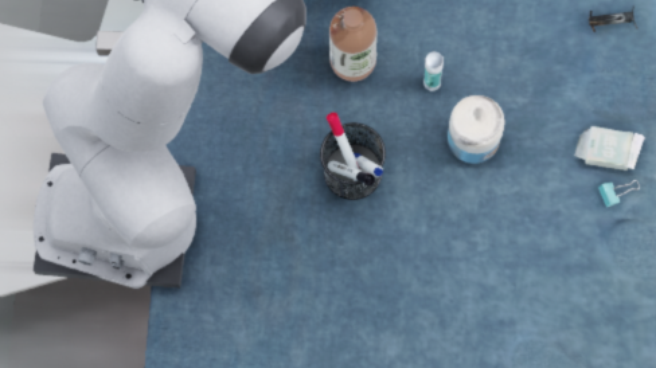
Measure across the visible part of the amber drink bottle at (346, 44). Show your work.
True size: about 6.4 cm
Edge pixels: (329, 44), (376, 44)
Size in the image = 376 - 329 = 47 px
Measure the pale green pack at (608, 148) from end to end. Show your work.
True size: about 8.7 cm
Edge pixels: (578, 143), (638, 153)
Size in the image = sqrt((638 - 578)^2 + (153 - 143)^2) = 61 px
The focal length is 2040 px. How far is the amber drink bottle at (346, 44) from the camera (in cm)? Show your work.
Depth = focal length * true size / size in the image = 2040 * 6.4 / 47 = 277.8 cm
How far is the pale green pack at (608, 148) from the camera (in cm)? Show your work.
Depth = focal length * true size / size in the image = 2040 * 8.7 / 61 = 291.0 cm
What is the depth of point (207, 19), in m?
2.26
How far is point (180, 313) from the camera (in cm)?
282.2
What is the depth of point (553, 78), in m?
2.95
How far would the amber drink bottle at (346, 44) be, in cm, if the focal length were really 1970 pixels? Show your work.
Depth = focal length * true size / size in the image = 1970 * 6.4 / 47 = 268.3 cm
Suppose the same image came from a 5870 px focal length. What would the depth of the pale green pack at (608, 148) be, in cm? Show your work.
Depth = focal length * true size / size in the image = 5870 * 8.7 / 61 = 837.2 cm
